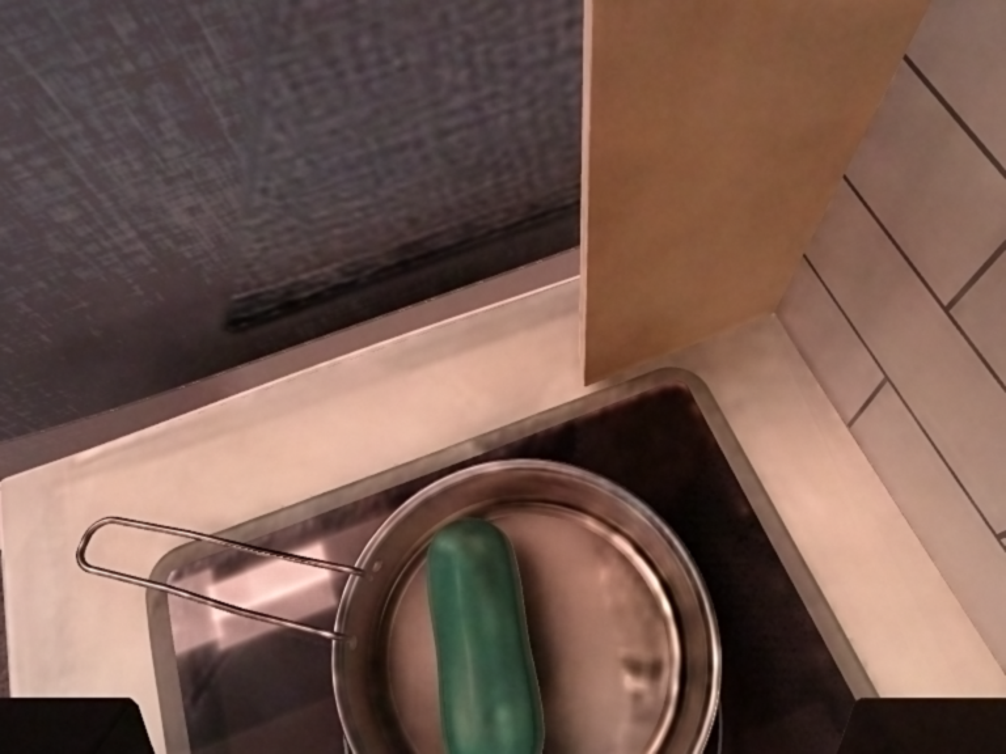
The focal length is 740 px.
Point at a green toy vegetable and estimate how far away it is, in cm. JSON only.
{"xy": [486, 653], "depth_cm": 19.2}
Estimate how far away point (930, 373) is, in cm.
19.3
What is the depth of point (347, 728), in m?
0.188
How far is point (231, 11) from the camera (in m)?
0.231
